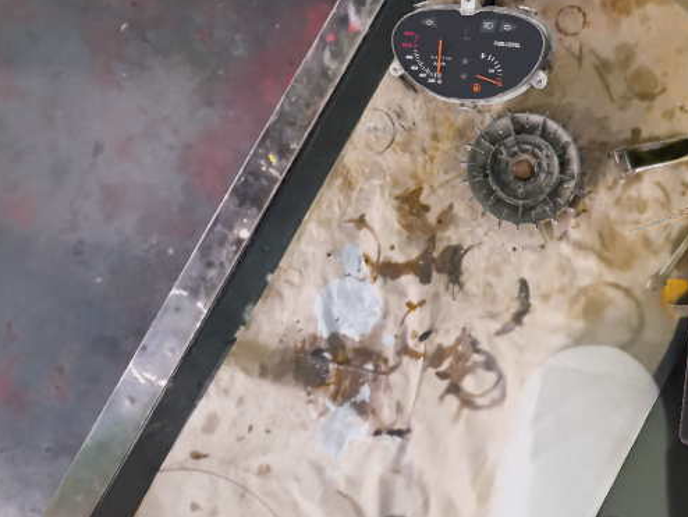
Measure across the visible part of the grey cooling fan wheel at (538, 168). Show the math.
Real size ≈ 13.0 cm
Opposite edges: (466, 174), (580, 166)
Size in the image = √((580 - 466)² + (174 - 166)²) = 114 px
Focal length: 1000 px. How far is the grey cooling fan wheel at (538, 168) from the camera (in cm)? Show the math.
Depth = focal length · real size / size in the image = 1000 · 13.0 / 114 = 114.0 cm
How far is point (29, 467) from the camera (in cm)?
195.0
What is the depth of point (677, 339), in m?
1.151
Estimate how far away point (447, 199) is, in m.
1.179
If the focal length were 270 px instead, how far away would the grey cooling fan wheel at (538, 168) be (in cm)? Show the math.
Depth = focal length · real size / size in the image = 270 · 13.0 / 114 = 30.8 cm
